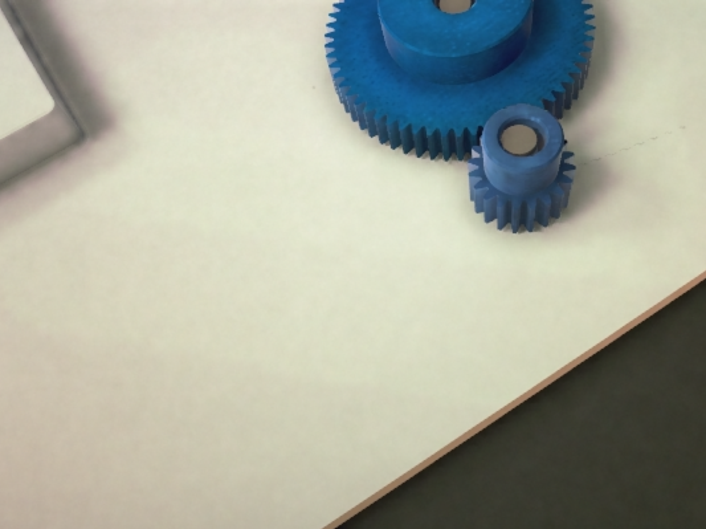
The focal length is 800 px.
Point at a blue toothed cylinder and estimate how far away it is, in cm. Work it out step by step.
Location: (530, 179)
Edges: (521, 105), (521, 224)
Size in pixels = 224 − 105 = 119 px
Real size ≈ 2.5 cm
Depth = focal length × real size / size in pixels = 800 × 2.5 / 119 = 16.8 cm
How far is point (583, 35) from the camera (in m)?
0.180
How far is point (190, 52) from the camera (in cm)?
20.7
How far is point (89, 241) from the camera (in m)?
0.185
